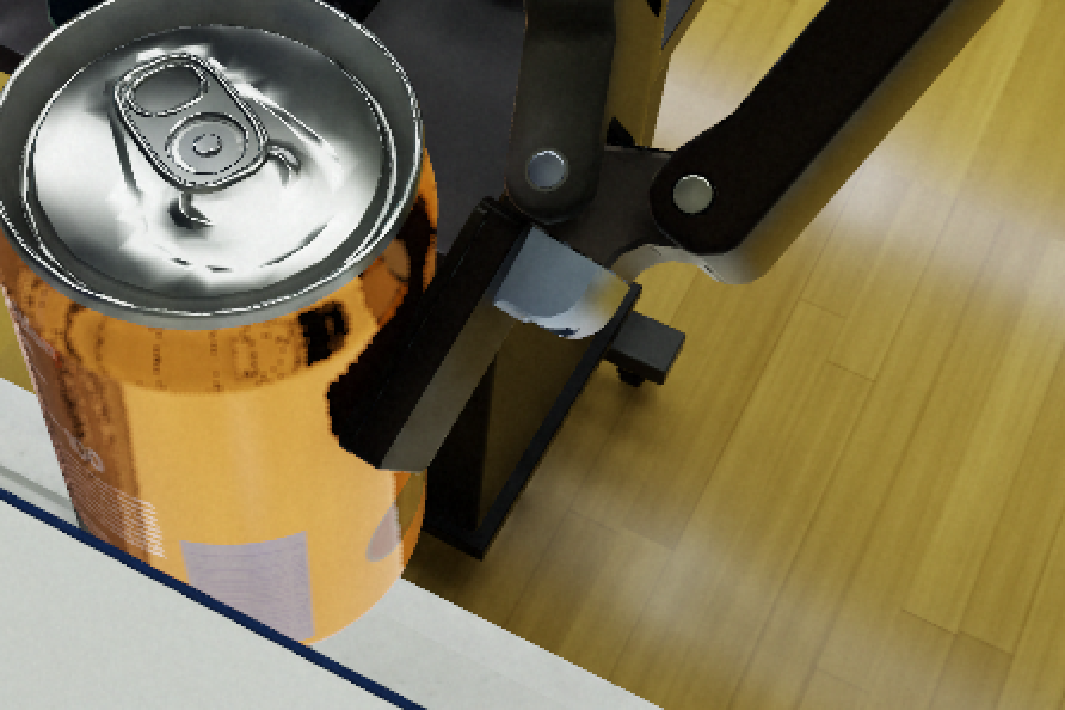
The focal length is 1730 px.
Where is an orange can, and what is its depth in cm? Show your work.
Location: (225, 144)
Edge pixels: (10, 311), (415, 311)
Span in the image = 415 - 10 = 405 px
True span: about 5.0 cm
Depth = focal length * true span / span in the image = 1730 * 5.0 / 405 = 21.4 cm
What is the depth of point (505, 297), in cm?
22.5
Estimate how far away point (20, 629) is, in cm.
7.4
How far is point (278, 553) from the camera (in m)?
0.248
